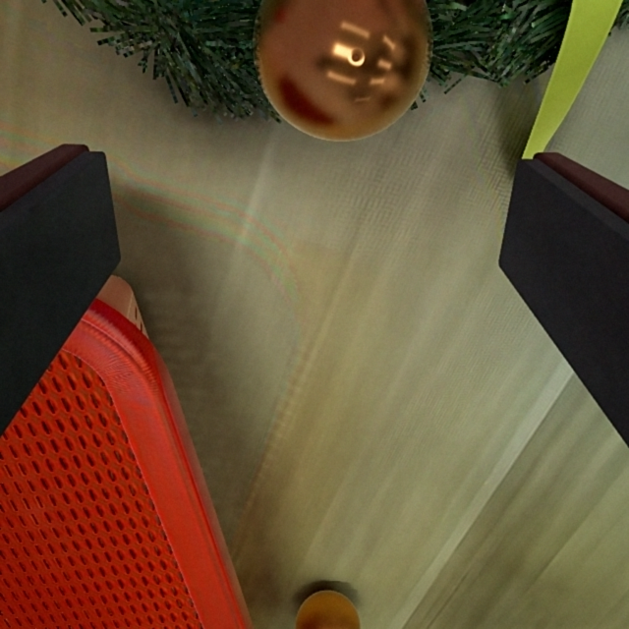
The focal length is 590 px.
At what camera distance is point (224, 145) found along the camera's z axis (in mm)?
236

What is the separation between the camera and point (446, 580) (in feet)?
1.196

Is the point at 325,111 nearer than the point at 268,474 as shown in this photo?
Yes

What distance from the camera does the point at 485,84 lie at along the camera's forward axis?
0.226 m

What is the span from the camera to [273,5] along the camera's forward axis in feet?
0.472

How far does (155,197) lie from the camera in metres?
0.246

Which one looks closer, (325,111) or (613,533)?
(325,111)

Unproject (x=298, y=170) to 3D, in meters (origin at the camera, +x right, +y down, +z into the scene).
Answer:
(-0.007, -0.059, 0.241)

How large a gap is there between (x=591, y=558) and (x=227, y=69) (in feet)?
1.127

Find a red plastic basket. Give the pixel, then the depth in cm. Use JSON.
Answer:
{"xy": [137, 370], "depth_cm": 15.5}

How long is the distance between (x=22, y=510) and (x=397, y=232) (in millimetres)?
257

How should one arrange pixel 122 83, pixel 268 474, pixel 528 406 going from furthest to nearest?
pixel 268 474 > pixel 528 406 > pixel 122 83

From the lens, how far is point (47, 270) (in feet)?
0.242

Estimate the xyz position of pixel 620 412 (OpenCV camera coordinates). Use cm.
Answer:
(3.4, 1.1, 6.5)

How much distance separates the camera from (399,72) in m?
0.145

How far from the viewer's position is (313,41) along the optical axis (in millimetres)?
139

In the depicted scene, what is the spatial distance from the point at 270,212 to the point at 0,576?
11.17 inches

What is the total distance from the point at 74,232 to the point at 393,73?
3.72 inches
